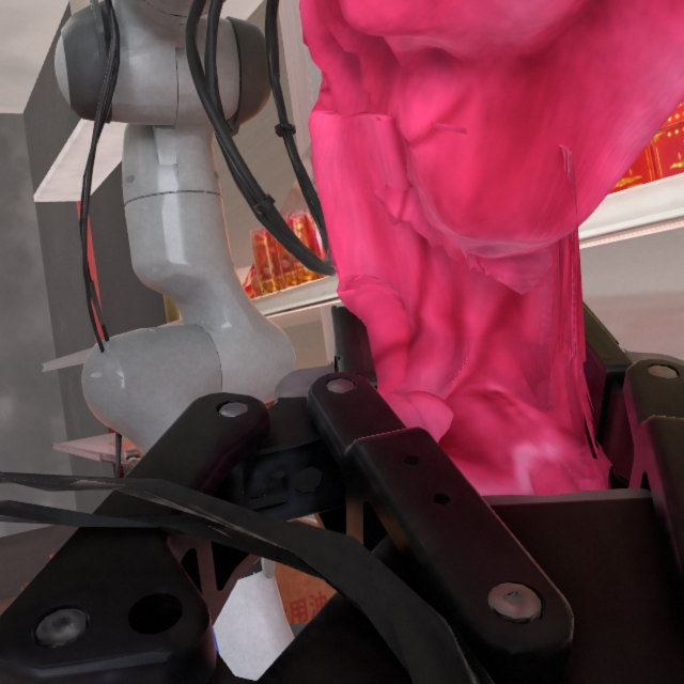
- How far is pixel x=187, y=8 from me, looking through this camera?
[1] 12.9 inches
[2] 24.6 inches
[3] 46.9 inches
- 2
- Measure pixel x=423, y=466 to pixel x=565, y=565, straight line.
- 0.8 inches
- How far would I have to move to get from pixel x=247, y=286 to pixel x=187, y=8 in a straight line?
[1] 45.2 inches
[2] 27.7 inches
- 1
